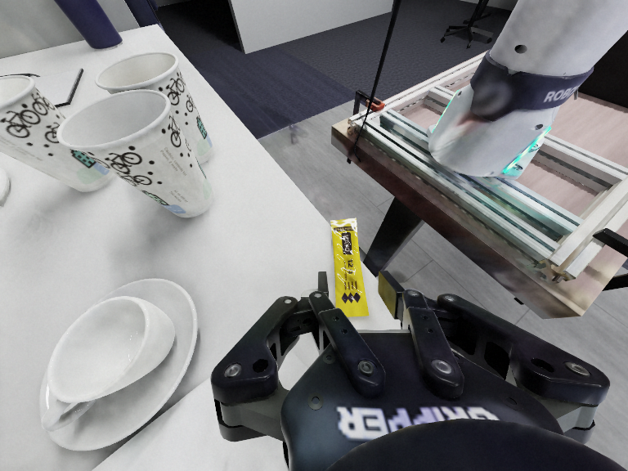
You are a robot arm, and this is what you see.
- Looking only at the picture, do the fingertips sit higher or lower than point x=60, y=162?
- The fingertips are lower in the picture.
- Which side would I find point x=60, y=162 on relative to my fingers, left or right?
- Point x=60, y=162 lies to the gripper's left.
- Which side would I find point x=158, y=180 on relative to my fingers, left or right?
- Point x=158, y=180 lies to the gripper's left.
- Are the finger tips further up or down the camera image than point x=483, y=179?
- In the camera image, the finger tips appear further down.
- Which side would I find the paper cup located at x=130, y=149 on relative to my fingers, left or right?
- The paper cup located at x=130, y=149 lies to the gripper's left.
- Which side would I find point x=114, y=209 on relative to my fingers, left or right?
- Point x=114, y=209 lies to the gripper's left.
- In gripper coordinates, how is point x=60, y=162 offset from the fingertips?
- Measured from the fingertips in gripper coordinates, point x=60, y=162 lies 35.4 cm to the left, 11.4 cm up and 9.0 cm forward.
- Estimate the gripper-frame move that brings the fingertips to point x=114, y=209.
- In the end effector's frame, the offset from the fingertips to point x=114, y=209 is 31.4 cm to the left, 5.3 cm up and 10.3 cm forward.
